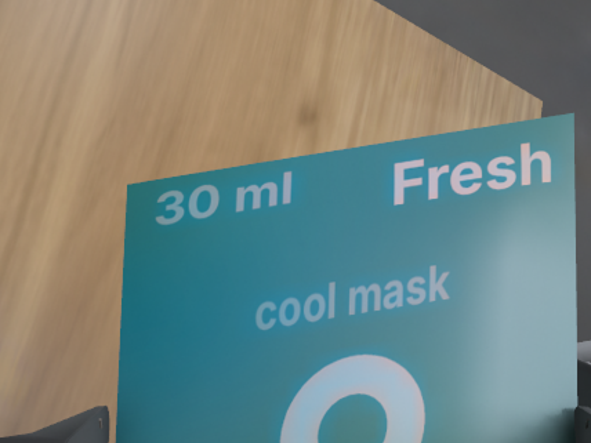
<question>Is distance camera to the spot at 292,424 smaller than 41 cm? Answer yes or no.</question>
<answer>yes</answer>
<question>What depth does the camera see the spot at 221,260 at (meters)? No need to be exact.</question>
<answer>about 0.19 m</answer>
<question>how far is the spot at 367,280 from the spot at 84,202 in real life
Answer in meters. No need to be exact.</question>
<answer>about 0.33 m</answer>
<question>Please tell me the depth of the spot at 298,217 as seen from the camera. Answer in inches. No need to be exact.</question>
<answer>about 8 in</answer>
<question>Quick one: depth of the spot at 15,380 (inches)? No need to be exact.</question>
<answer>about 18 in</answer>
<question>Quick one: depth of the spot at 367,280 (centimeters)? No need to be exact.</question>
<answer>about 19 cm</answer>
